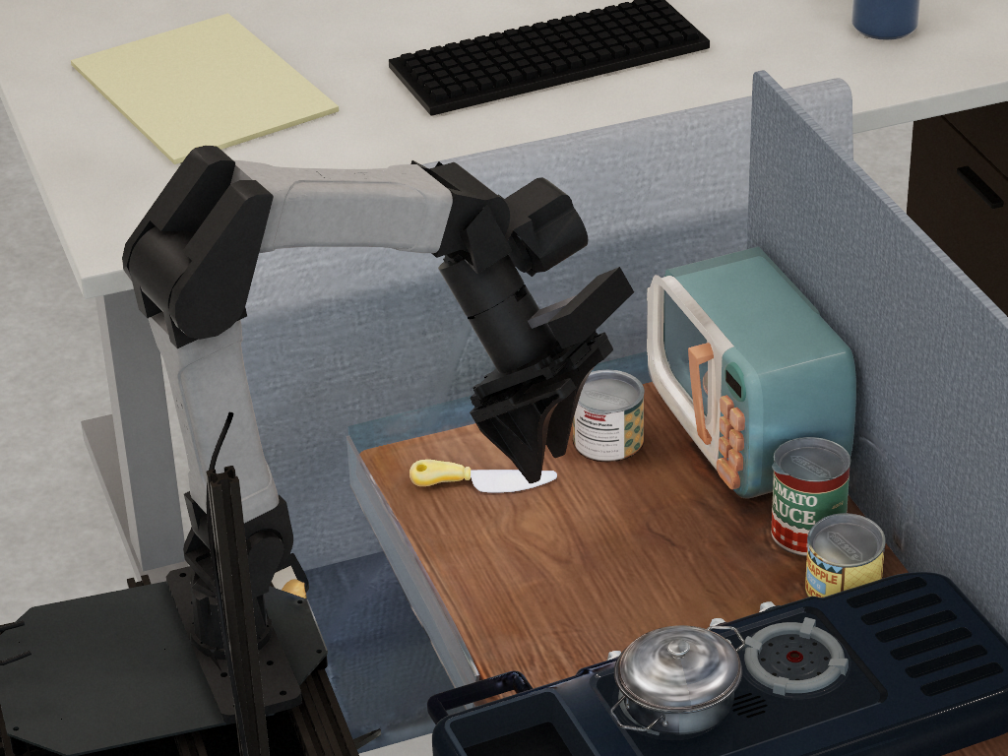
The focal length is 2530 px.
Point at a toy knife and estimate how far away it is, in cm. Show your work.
Pixel: (450, 472)
Endpoints: (409, 471), (544, 483)
Apparent size = sqrt((544 - 409)**2 + (483 - 471)**2) = 136 px
Actual size ~ 12.2 cm
Distance from the camera = focal length * actual size / apparent size = 2530 * 12.2 / 136 = 227.0 cm
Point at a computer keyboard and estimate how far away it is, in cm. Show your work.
Pixel: (567, 60)
Endpoints: (406, 87), (688, 21)
Apparent size = sqrt((688 - 406)**2 + (87 - 21)**2) = 290 px
Actual size ~ 35.7 cm
Distance from the camera = focal length * actual size / apparent size = 2530 * 35.7 / 290 = 311.5 cm
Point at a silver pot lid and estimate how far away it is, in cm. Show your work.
Pixel: (694, 671)
Endpoints: (618, 667), (740, 667)
Apparent size = 740 - 618 = 122 px
Actual size ~ 9.4 cm
Distance from the camera = focal length * actual size / apparent size = 2530 * 9.4 / 122 = 194.9 cm
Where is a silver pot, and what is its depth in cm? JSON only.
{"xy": [675, 726], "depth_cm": 193.9}
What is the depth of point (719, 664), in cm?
195.0
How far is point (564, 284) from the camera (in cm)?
254.5
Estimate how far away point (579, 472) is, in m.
2.303
